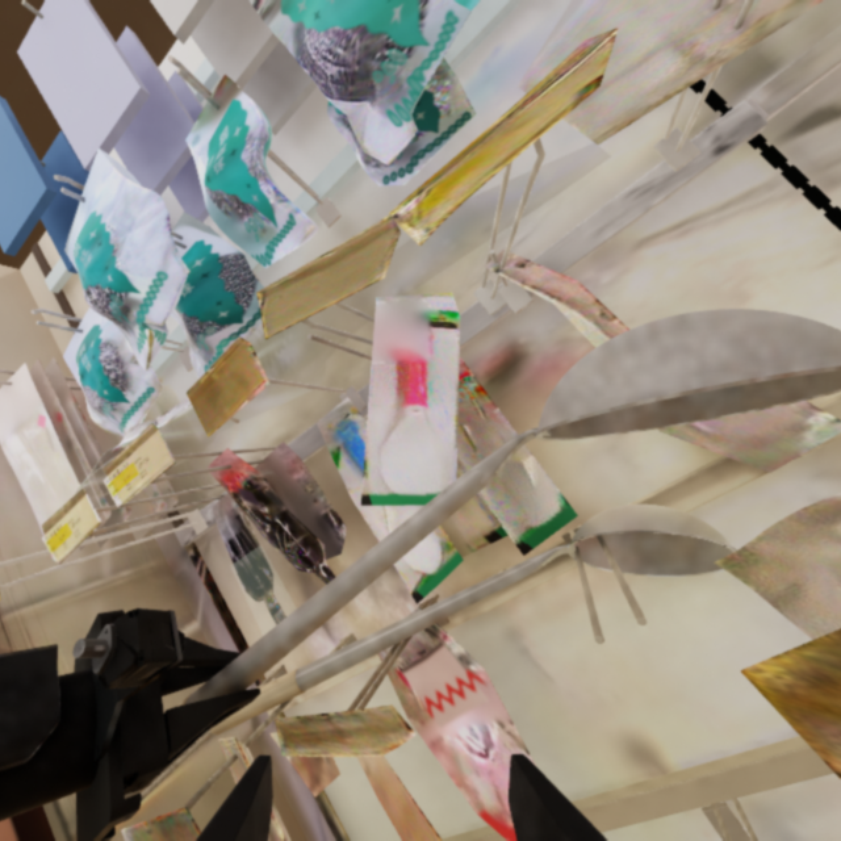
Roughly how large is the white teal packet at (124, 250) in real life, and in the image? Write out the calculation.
Real size ≈ 17.6 cm
Edges: (90, 169), (164, 345)
Size in the image = sqrt((164 - 90)^2 + (345 - 169)^2) = 191 px
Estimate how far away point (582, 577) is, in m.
0.325
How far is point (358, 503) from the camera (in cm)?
51.0
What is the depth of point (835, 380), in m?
0.180
